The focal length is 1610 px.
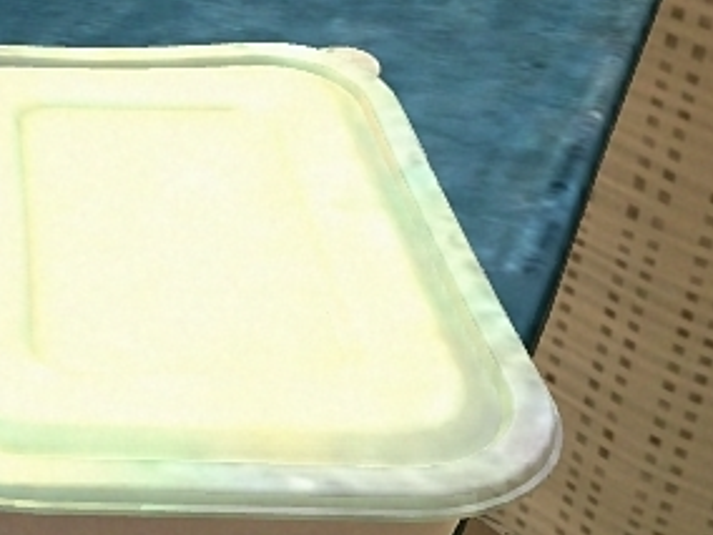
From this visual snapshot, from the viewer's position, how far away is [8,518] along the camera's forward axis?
12.08 inches

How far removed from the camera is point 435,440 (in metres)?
0.310

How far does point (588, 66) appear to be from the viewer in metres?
0.588

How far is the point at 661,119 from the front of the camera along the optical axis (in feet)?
3.862

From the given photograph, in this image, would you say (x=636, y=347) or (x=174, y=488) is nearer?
(x=174, y=488)

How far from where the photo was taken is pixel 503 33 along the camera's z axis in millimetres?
606

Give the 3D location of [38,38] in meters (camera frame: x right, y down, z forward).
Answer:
(-0.113, -0.081, 0.564)

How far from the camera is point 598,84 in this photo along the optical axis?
1.889ft

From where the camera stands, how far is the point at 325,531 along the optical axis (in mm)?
315

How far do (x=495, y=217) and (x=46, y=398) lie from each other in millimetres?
213

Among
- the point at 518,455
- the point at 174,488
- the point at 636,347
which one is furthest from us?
the point at 636,347

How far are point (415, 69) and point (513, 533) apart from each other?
917 mm

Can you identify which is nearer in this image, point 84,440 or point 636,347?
point 84,440

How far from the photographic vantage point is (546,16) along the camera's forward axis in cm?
62.4

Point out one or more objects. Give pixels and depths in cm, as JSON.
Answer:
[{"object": "off-white food container", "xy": [375, 362], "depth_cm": 32.8}]

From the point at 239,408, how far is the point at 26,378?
42 millimetres

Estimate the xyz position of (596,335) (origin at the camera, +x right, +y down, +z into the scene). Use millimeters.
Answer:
(188, 53, 1288)

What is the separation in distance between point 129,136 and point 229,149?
1.01 inches
